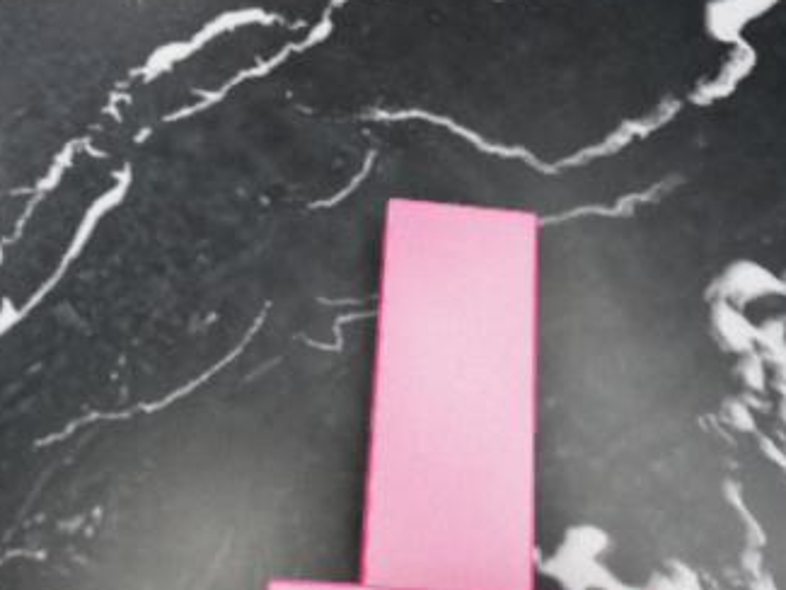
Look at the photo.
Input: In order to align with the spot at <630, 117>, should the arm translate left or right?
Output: right
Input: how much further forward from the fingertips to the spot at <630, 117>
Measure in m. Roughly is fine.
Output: approximately 0.17m
